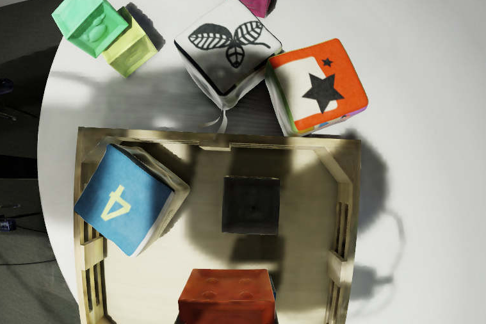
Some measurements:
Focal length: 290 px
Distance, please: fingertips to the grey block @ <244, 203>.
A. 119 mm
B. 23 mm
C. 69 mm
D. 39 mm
A
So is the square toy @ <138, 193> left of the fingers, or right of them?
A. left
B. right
A
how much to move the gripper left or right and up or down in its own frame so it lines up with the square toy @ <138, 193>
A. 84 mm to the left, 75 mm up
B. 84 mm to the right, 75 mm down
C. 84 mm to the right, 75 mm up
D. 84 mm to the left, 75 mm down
A
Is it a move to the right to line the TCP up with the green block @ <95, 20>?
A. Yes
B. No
B
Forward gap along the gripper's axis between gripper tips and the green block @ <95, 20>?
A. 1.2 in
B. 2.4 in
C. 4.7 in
B
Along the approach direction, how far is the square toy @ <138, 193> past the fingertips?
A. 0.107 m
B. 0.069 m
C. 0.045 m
B
